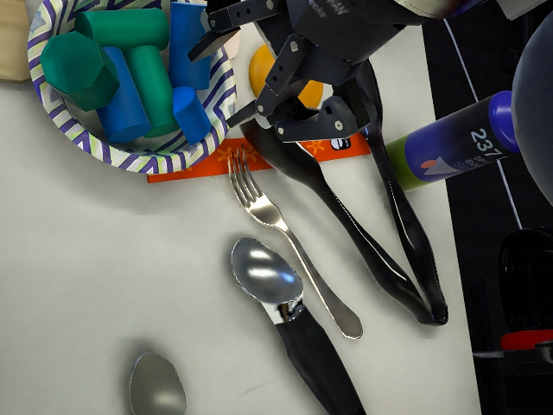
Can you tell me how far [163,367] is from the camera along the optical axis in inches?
16.80

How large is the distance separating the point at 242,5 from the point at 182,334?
0.231 meters

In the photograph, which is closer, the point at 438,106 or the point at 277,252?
the point at 277,252

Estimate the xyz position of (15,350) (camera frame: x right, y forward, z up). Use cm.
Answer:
(-16.0, 39.4, -8.8)

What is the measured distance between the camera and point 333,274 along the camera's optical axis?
21.30 inches

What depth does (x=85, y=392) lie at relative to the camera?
410mm

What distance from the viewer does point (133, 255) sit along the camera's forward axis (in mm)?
449

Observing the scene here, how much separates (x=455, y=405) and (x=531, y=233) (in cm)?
24.9

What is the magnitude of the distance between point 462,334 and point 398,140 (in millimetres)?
195

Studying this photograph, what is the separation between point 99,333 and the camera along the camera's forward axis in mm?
424

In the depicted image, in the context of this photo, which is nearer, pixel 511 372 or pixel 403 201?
pixel 403 201

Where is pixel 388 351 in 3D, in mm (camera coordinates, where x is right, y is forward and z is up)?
(97, 554, -125)

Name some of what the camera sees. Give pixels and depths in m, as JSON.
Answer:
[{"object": "green block", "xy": [110, 29], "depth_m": 0.436}, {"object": "silver fork", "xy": [345, 322], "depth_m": 0.533}, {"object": "blue block", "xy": [127, 102], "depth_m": 0.429}, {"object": "silver spoon", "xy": [158, 387], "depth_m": 0.430}]

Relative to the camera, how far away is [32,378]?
395 mm

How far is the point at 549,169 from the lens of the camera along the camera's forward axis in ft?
0.572

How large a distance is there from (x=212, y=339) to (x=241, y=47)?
246mm

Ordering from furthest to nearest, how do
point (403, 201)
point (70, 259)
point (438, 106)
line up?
point (438, 106)
point (403, 201)
point (70, 259)

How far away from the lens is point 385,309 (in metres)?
0.564
